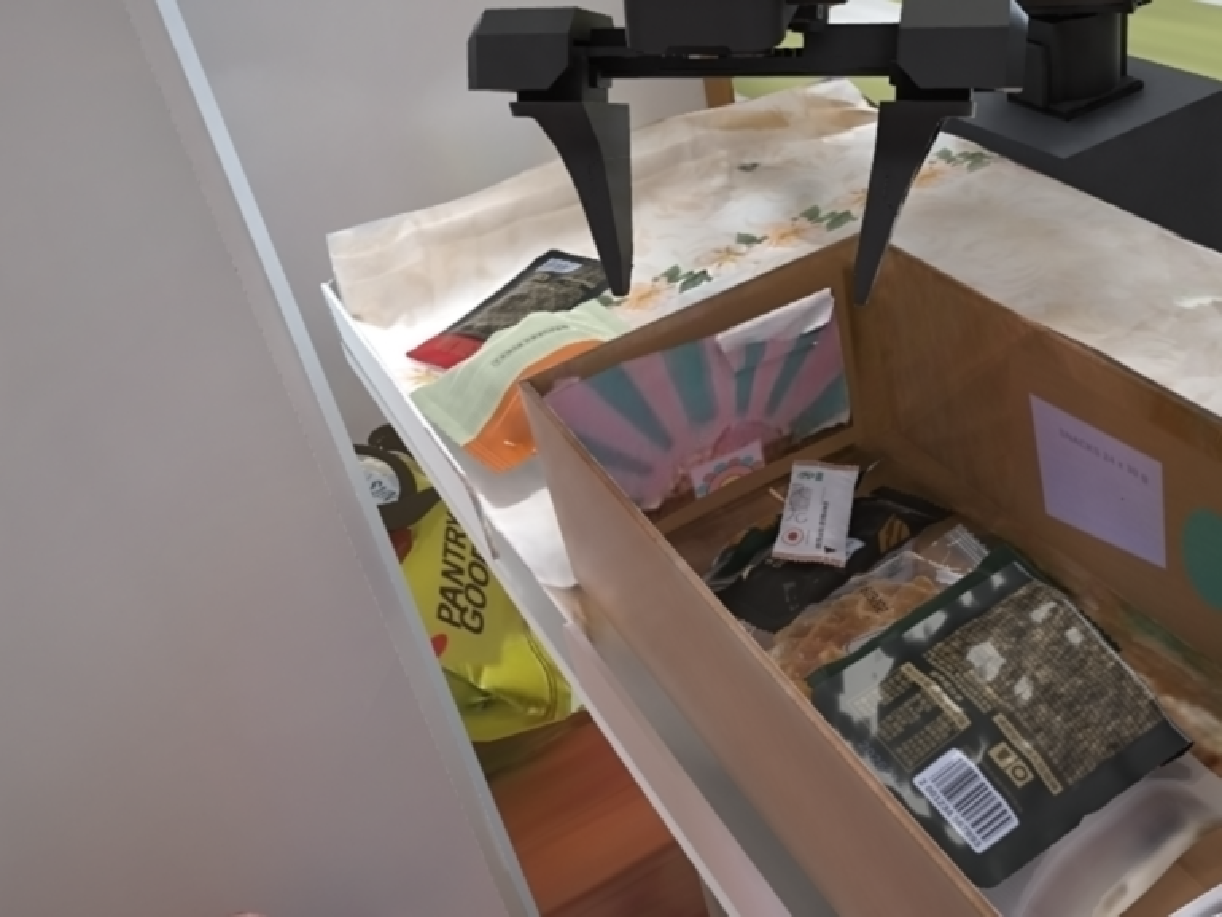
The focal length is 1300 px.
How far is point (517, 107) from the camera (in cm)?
45.0
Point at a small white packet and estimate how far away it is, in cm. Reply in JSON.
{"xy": [802, 529], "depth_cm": 49.3}
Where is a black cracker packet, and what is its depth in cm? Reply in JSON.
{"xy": [871, 521], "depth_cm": 50.6}
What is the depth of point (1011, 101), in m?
0.896
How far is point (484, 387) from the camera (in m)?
0.658
